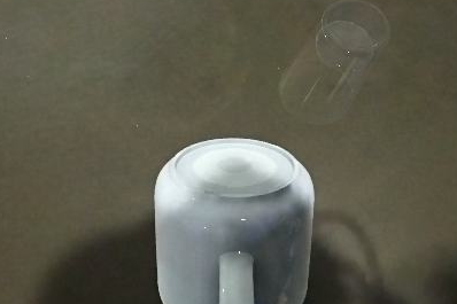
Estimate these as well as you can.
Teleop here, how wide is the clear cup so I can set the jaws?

Approximately 5.7 cm.

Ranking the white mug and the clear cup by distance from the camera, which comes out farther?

I think the clear cup.

